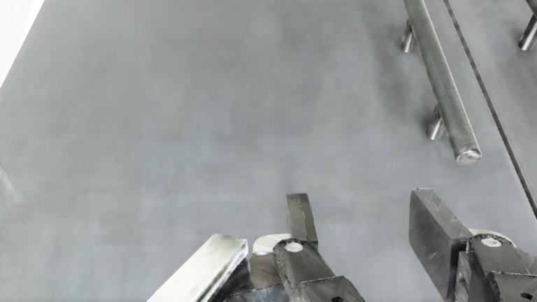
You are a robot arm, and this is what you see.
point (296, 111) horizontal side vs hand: left
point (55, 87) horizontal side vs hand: left
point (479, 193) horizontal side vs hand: right
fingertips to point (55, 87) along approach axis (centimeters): 14
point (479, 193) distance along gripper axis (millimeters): 64
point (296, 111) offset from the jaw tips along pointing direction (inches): 5
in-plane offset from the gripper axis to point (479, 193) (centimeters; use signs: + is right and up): [8, -2]
